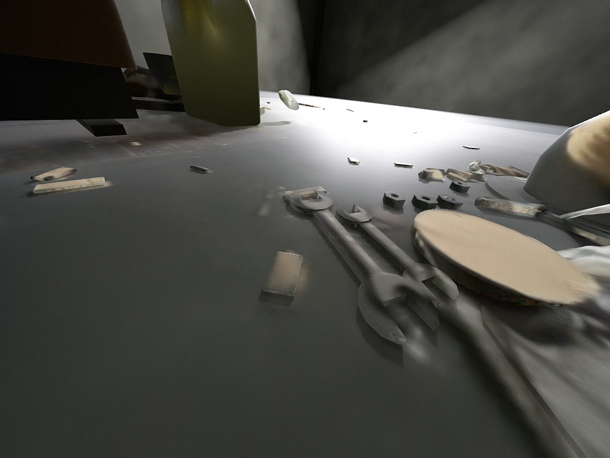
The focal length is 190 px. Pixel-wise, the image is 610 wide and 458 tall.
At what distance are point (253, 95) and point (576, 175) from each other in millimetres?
711

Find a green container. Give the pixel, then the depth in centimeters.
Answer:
(216, 43), 47.6 centimeters

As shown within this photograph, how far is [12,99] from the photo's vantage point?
1.109 feet

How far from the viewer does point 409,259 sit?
0.16 m

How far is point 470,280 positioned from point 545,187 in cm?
29.2

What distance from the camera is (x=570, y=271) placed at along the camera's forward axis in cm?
15.5

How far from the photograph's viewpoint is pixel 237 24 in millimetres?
485

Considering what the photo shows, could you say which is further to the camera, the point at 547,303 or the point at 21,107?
the point at 21,107

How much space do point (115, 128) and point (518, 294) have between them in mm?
653

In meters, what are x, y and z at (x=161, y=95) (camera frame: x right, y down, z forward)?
(-0.610, -0.567, 0.808)

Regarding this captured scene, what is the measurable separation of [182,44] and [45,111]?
376 mm

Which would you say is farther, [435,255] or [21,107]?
[21,107]

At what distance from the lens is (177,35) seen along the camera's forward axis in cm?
54.1

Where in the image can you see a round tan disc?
(469,260)

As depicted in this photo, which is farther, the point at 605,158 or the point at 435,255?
the point at 605,158

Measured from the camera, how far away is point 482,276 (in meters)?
0.14

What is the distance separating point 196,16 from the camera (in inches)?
18.20

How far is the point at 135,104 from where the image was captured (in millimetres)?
710

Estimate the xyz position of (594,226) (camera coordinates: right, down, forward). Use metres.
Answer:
(0.360, -0.003, 0.237)
